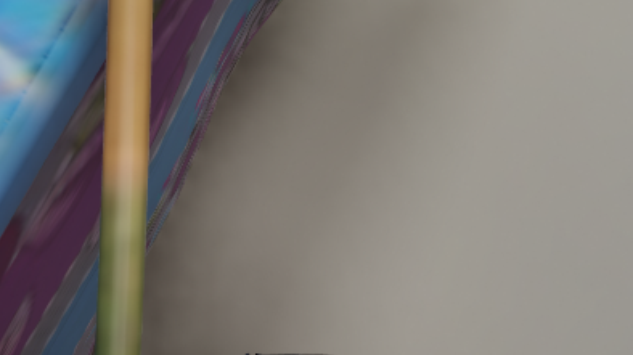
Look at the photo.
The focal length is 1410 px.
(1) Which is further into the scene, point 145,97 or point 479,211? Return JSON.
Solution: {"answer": "point 479,211"}
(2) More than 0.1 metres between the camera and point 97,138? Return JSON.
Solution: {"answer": true}
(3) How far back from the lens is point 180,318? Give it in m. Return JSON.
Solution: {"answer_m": 0.887}
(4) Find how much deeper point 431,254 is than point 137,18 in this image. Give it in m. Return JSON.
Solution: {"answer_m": 0.709}
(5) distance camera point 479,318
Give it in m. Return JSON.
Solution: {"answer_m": 0.901}
